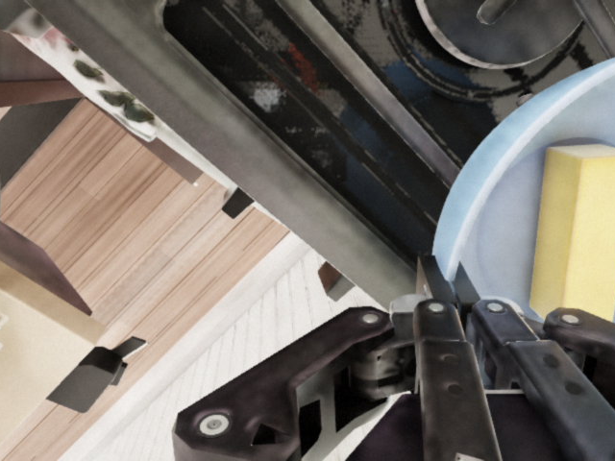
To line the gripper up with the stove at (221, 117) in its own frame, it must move 2.1 in up.
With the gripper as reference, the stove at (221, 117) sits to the left.
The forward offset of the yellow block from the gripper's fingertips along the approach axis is 0.9 in.
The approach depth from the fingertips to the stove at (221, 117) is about 2.0 in.
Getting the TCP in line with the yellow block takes 2.6 in right and 0.2 in up.
